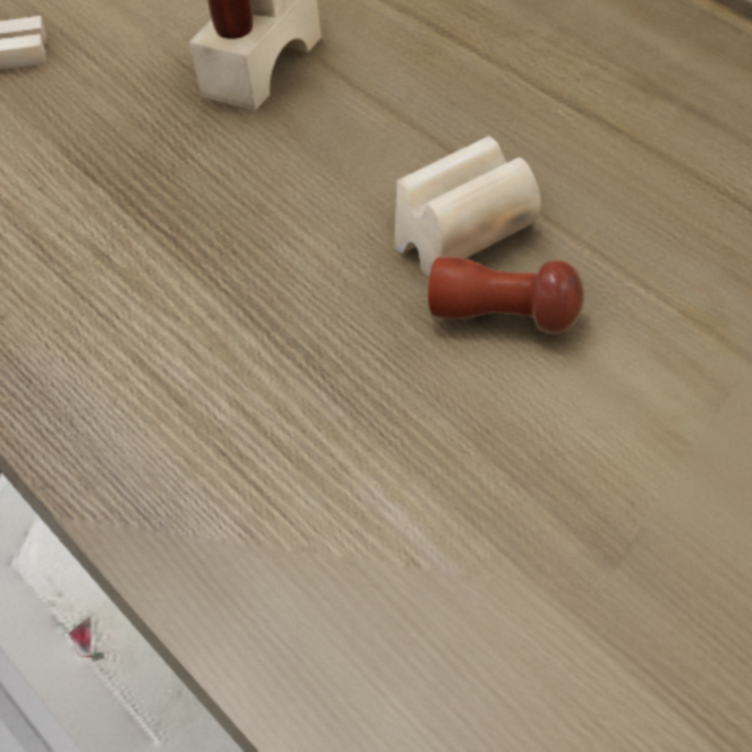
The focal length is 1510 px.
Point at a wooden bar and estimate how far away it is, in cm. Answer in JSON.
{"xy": [7, 49], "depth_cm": 70.7}
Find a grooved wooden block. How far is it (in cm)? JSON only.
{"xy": [439, 217], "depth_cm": 58.3}
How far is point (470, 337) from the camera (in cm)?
58.1
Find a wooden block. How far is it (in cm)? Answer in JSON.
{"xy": [225, 73], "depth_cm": 67.6}
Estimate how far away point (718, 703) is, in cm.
46.7
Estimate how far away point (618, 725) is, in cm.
46.3
